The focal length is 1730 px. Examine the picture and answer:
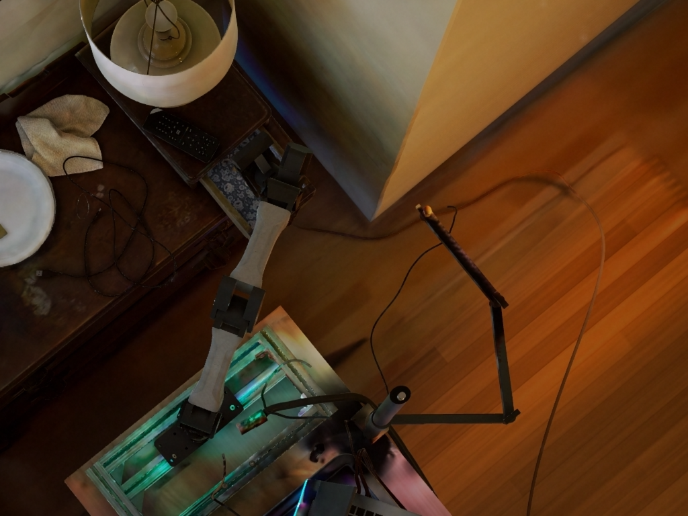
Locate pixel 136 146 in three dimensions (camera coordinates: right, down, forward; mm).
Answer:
(-459, -246, 3811)

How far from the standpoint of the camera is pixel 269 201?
3498mm

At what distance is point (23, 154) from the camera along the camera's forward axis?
3773 mm

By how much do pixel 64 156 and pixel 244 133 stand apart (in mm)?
408

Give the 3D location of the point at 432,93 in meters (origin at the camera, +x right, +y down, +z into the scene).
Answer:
(0.172, -0.321, 3.357)

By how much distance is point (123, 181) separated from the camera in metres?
3.797

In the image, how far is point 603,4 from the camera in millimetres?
4187

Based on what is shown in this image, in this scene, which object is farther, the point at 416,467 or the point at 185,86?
the point at 416,467

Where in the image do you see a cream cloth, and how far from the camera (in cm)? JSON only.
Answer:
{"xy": [51, 146], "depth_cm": 376.4}

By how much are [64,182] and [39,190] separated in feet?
0.212

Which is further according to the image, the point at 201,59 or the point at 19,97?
the point at 19,97

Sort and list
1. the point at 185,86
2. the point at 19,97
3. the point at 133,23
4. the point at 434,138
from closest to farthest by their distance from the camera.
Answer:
the point at 185,86
the point at 133,23
the point at 19,97
the point at 434,138

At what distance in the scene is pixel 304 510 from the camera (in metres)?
3.497

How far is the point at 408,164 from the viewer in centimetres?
414.8

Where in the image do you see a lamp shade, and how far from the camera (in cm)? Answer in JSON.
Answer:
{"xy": [194, 88], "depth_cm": 331.5}

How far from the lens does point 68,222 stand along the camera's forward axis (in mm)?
3777

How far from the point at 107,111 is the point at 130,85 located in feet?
1.829

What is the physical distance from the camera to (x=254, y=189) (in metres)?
3.675

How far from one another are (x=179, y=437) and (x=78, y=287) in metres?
0.395

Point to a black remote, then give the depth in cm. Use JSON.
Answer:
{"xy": [177, 137], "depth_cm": 366.7}

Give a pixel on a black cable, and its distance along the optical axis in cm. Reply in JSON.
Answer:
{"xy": [43, 274], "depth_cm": 374.5}
